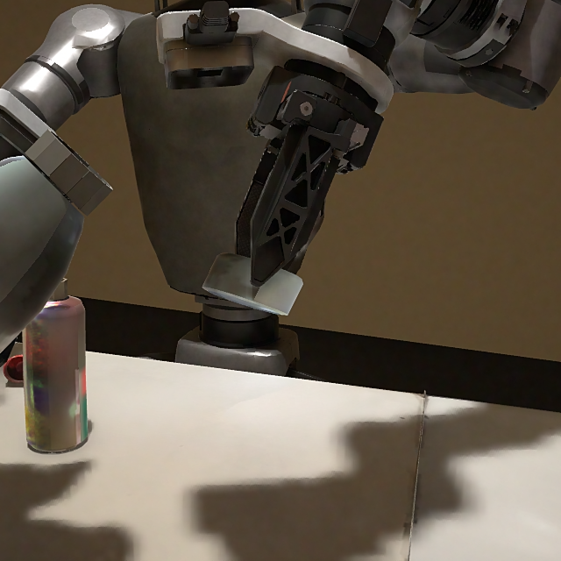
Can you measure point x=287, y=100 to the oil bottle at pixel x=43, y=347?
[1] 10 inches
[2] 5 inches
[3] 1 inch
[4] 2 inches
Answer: 1
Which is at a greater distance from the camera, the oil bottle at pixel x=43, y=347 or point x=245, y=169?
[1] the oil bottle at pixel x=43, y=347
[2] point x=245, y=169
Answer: 2
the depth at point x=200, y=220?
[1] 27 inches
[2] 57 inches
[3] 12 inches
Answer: 1
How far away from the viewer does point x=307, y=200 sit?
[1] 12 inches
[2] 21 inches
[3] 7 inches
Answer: 1
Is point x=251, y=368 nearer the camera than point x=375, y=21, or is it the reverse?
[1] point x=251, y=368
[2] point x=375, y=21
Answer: 2
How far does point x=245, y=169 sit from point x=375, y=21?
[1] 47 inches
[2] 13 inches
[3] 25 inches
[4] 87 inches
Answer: 2
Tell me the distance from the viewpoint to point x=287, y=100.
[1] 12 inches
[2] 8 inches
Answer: 1
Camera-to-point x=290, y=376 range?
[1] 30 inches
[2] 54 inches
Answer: 1
